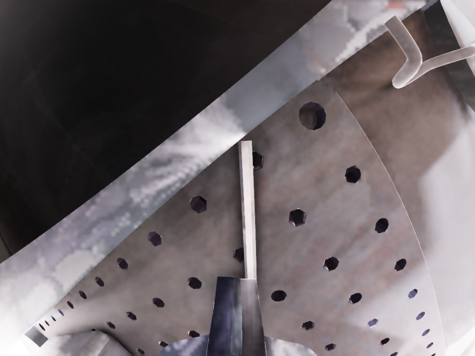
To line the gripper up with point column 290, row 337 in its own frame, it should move 0.026 metres right and 0.038 metres down.
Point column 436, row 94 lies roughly 0.126 metres from the fingertips.
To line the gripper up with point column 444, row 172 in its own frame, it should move 0.104 metres right and 0.043 metres up.
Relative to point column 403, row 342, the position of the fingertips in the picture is higher.
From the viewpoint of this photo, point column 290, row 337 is 0.087 metres away.
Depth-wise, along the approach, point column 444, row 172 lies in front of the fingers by 0.016 metres.
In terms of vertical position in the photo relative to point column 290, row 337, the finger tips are further up.
